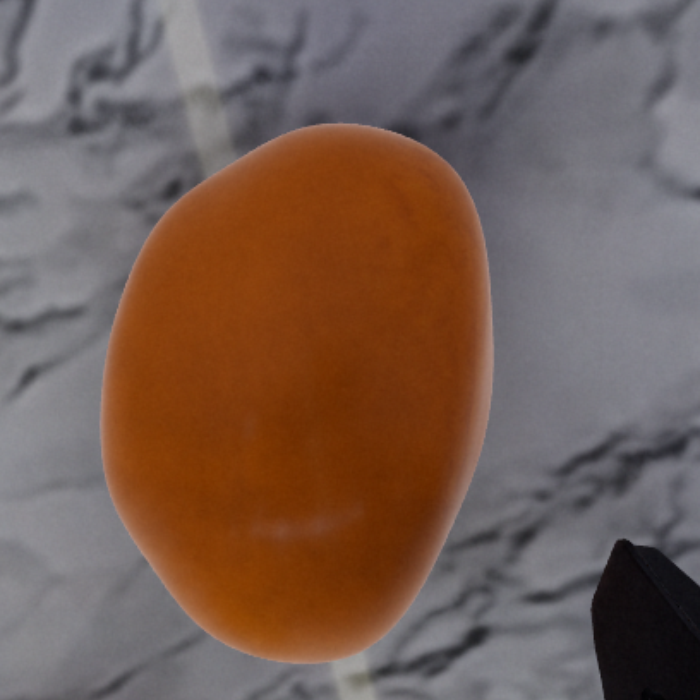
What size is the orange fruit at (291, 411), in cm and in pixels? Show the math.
Physical size: about 7.3 cm
Opposite edges: (244, 653), (349, 123)
Size in the image = sqrt((349 - 244)^2 + (653 - 123)^2) = 540 px
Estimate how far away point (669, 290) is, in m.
0.160
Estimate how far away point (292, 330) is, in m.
0.095
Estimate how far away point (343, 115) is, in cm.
16.2
